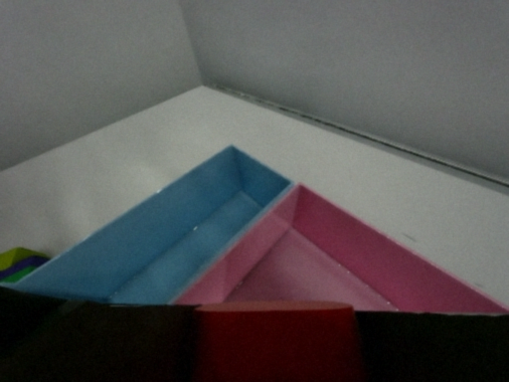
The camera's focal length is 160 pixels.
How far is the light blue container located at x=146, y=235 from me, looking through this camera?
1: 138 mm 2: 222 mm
1
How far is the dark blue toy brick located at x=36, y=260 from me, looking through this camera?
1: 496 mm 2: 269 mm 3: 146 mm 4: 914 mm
3
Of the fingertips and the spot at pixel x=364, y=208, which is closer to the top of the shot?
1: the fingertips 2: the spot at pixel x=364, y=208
2
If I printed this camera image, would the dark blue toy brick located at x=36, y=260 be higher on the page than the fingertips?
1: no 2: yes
2
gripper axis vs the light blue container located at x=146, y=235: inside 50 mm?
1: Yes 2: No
2
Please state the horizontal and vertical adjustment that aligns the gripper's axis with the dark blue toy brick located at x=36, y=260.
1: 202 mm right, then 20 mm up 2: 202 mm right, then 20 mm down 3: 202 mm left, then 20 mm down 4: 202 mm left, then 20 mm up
3
